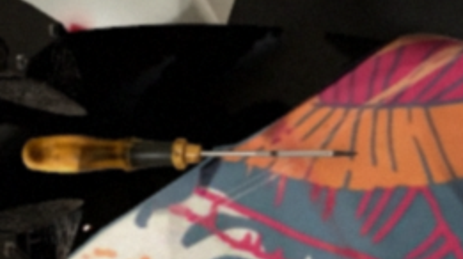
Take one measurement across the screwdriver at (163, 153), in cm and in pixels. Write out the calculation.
Physical size ≈ 16.5 cm
Endpoints: (23, 153), (358, 153)
Apparent size = 358 - 23 = 335 px
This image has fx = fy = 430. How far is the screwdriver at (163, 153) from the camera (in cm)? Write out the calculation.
Depth = focal length * physical size / apparent size = 430 * 16.5 / 335 = 21.2 cm
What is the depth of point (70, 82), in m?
0.168
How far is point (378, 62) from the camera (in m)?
0.191
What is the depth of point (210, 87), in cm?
21.9
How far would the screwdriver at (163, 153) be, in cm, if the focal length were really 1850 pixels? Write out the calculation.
Depth = focal length * physical size / apparent size = 1850 * 16.5 / 335 = 91.1 cm
